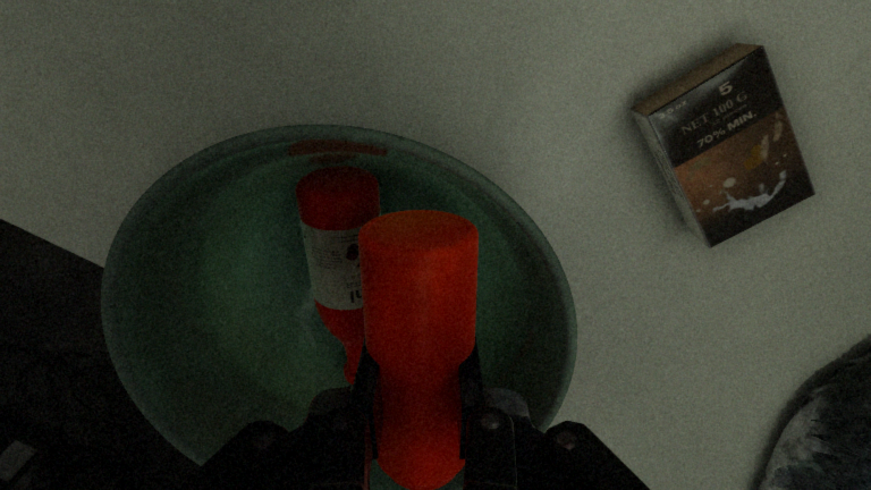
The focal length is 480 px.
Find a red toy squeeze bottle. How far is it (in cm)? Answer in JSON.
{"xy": [420, 442], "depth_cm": 15.2}
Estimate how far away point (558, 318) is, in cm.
16.8
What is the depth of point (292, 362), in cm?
23.9
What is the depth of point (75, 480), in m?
1.468
